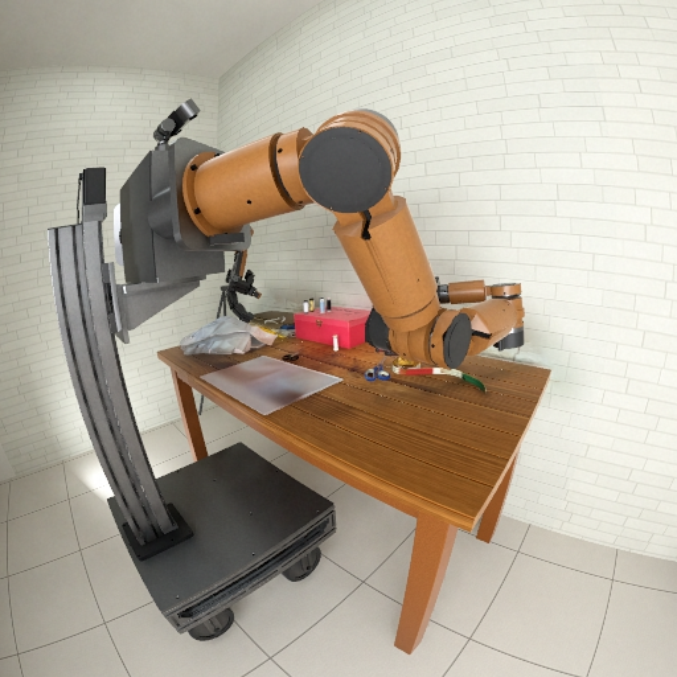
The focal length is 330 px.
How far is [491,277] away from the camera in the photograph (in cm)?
108.3

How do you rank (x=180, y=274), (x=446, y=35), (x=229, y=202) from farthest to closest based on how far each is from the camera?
(x=446, y=35)
(x=180, y=274)
(x=229, y=202)

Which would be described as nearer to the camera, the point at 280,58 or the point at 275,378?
the point at 275,378

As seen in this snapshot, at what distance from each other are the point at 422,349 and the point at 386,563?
1019 millimetres

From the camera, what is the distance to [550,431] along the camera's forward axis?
1.03m

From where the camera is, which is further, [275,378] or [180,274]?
[275,378]

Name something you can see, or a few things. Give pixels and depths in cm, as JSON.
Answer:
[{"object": "whitish rectangular sheet", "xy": [283, 380], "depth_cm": 96.4}, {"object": "coiled measuring tape", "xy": [464, 377], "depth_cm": 89.3}, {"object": "crumpled white cloth", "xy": [225, 340], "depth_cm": 123.6}]

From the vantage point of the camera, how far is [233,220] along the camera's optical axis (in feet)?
1.61

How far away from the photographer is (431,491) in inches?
18.83

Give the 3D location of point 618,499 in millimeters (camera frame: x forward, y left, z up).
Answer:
(839, -1080, -621)

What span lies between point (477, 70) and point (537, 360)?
1.10 meters

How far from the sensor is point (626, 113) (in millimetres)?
575

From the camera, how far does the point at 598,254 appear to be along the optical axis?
0.80 m

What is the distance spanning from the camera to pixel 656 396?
2.366 feet

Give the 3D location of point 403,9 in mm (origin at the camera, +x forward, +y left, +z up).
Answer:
(927, -292, 1468)

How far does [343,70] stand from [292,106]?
15.33 inches

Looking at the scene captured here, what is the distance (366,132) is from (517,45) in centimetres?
109.0

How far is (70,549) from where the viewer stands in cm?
93.6
